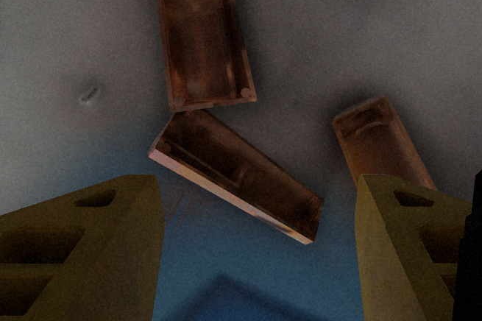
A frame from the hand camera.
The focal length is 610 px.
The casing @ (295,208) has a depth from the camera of 16.8 cm.
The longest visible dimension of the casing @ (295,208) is 4.9 cm.
